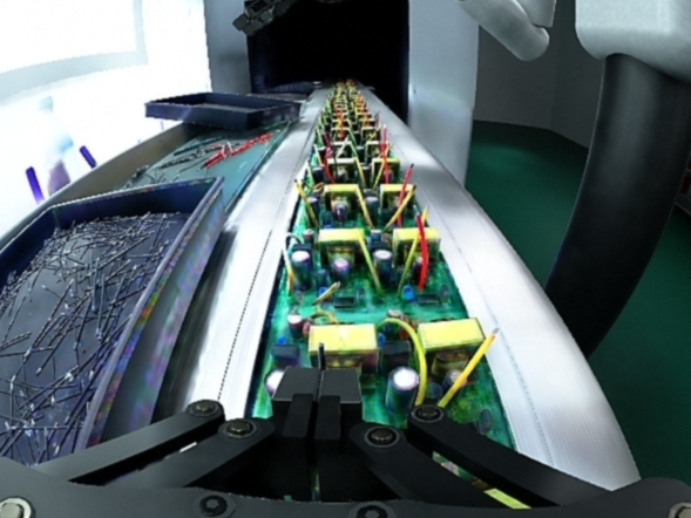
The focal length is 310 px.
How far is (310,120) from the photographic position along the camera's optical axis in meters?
0.526

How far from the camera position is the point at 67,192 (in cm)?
19.4

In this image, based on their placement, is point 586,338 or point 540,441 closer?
point 540,441

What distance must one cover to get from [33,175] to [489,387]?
57.5cm

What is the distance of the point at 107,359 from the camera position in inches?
3.44

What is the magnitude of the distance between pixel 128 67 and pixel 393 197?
3.124 ft

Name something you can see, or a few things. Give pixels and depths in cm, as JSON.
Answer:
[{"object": "black tray", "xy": [256, 116], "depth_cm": 38.7}]

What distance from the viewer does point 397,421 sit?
100 millimetres

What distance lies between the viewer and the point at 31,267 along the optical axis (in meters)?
0.138

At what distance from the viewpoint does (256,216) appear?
217mm

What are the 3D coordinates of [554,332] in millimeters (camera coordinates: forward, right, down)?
(120, 98, 35)

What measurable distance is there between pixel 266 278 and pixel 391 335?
2.77 inches

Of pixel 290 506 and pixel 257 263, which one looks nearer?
pixel 290 506

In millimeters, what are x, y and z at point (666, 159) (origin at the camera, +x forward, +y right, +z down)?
(175, 318, -94)

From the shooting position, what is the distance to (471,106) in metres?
1.029

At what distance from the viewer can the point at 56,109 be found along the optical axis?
0.411 m

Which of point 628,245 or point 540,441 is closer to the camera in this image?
point 540,441

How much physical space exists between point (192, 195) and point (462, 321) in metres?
0.172
